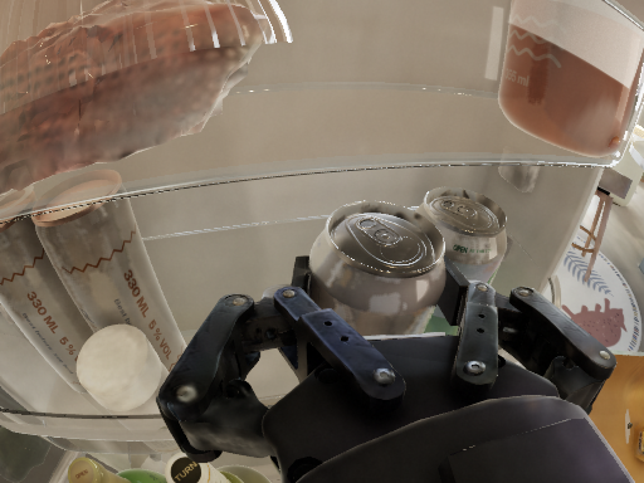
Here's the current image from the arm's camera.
From this vantage point, how far off is the stool located at (618, 186)? roughly 1.196 m
For this photo, is the spot at pixel (14, 350) or the spot at pixel (585, 354) closer to the camera? the spot at pixel (585, 354)
Let me know the depth of the spot at pixel (367, 234). roughly 0.143 m
